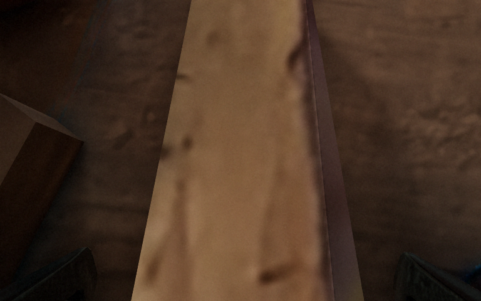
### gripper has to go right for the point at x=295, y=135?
yes

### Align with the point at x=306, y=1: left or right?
right

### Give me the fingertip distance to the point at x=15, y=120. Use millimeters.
85 mm

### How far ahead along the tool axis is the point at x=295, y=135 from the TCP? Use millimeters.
8 mm

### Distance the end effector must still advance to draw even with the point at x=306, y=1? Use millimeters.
33 mm

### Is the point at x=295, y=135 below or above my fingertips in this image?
above

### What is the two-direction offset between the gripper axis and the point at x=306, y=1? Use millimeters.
right by 19 mm / up by 76 mm

